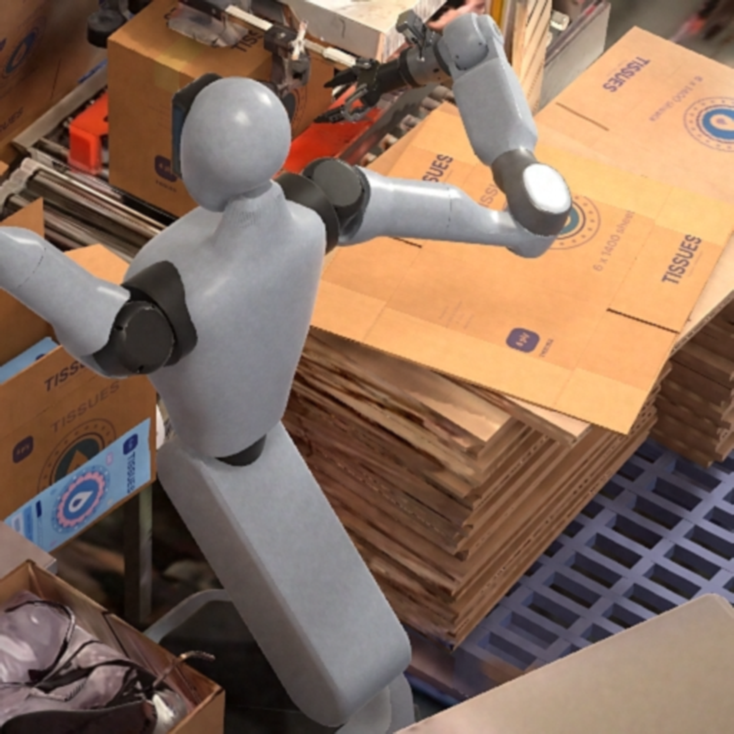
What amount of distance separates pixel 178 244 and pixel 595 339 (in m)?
0.938

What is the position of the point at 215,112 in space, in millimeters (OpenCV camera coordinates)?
(-202, -340, 3539)

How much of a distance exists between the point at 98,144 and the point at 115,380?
0.858 meters

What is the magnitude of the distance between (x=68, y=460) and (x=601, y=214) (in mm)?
1057

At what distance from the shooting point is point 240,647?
4207 mm

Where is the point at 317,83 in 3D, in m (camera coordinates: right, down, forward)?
(-0.092, -0.526, 4.927)

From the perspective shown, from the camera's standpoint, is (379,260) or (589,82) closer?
(379,260)

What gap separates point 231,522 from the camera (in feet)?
13.065

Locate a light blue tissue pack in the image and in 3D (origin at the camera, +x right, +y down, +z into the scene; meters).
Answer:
(122, 473), at (-0.402, 0.176, 4.357)

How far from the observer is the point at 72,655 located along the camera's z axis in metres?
3.695

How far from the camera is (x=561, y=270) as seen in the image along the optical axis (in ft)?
14.784

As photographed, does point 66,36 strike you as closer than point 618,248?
No

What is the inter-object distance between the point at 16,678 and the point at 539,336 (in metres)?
1.141

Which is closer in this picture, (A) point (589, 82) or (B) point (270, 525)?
(B) point (270, 525)

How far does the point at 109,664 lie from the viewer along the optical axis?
367.2cm

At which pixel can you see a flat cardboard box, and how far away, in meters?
[561, 432], 4.258 meters

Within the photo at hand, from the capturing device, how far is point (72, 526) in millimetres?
4321

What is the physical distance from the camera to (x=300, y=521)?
4042mm

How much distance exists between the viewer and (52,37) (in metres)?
5.139
